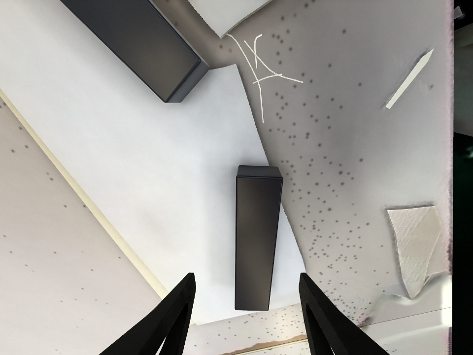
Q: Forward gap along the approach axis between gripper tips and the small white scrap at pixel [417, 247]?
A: Still 6.7cm.
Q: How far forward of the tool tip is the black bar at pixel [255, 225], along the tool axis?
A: Approximately 4.1cm.
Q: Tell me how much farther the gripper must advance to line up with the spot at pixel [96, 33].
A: Around 4.1cm forward.
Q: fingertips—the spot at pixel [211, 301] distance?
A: The spot at pixel [211, 301] is 14.0cm away.
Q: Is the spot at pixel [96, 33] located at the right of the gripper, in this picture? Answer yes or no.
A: no
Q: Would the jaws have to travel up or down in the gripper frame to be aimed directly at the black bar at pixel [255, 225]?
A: Go up.
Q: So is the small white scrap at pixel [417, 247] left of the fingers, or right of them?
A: Right, that's it.
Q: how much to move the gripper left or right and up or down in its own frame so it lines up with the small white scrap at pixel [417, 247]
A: Shift 17.1cm right and 3.5cm down.
